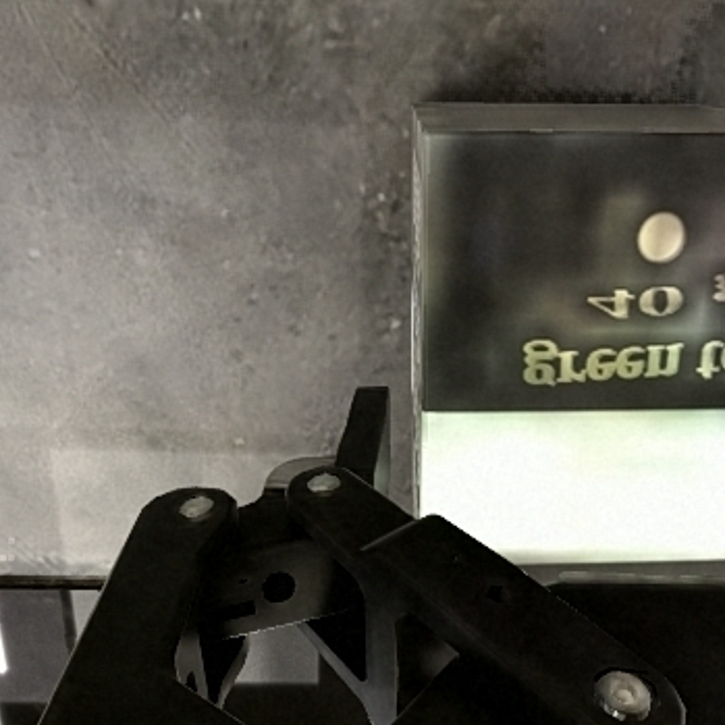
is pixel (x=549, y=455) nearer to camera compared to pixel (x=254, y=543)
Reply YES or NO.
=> NO
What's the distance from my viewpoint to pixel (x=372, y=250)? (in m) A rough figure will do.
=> around 0.23 m
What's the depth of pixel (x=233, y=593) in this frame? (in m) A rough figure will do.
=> around 0.11 m
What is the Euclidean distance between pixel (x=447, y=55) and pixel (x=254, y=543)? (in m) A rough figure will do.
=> around 0.15 m
